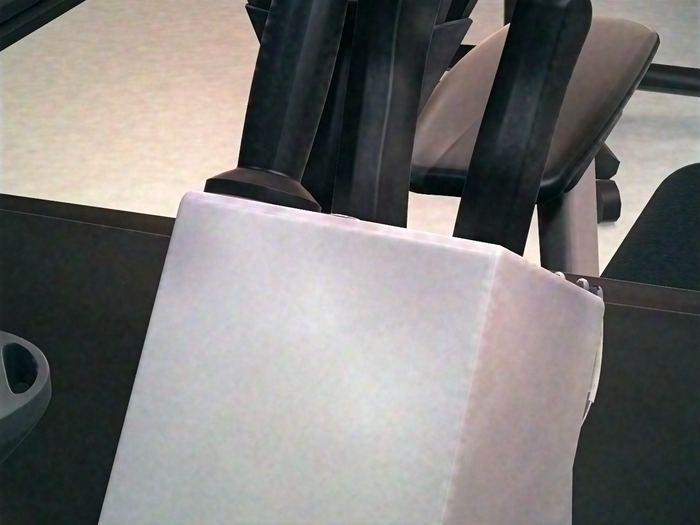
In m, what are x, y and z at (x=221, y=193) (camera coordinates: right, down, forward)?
(-0.025, -0.014, 0.390)

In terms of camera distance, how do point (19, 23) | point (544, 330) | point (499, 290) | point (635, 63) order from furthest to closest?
point (635, 63), point (19, 23), point (544, 330), point (499, 290)

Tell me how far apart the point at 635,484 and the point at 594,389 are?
127 millimetres

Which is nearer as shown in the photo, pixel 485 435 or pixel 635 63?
pixel 485 435

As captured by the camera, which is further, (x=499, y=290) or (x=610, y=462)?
(x=610, y=462)

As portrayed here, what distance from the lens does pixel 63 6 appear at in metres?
0.944

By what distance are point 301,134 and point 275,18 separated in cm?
2.4

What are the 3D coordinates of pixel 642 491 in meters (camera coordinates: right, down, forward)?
(0.079, 0.062, 0.541)

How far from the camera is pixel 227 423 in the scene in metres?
0.375

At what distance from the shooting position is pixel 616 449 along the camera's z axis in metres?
0.562

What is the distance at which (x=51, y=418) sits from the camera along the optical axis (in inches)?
23.08

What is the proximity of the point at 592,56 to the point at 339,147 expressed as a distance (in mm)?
691

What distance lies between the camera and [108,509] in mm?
382

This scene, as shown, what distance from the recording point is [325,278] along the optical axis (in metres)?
0.373

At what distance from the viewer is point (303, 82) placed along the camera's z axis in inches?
15.53

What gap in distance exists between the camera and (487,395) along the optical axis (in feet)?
1.194

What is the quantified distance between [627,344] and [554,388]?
229mm

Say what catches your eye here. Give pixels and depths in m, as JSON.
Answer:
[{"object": "toy knife", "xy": [508, 207], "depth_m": 0.370}]
